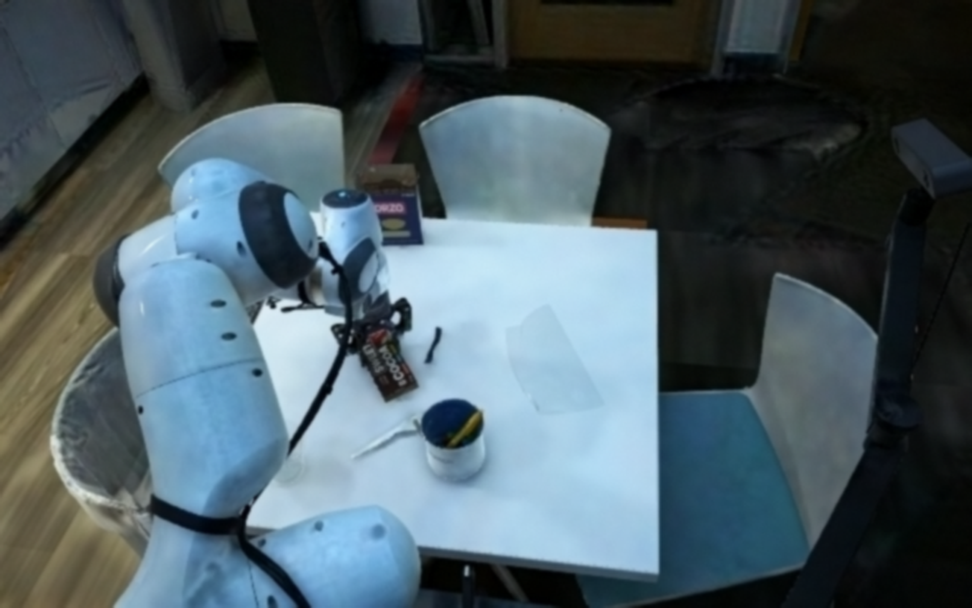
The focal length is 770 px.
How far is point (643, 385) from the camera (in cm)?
132.8
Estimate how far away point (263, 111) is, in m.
1.93
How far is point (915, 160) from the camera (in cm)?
71.6
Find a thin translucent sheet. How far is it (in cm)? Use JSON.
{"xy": [567, 391], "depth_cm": 132.5}
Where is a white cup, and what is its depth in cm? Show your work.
Pixel: (457, 414)
Edge pixels: (440, 401), (470, 475)
Apparent size = √((470 − 440)² + (475 − 401)²) = 80 px
Real size ≈ 12.4 cm
Depth = focal length × real size ÷ apparent size = 770 × 12.4 ÷ 80 = 119.3 cm
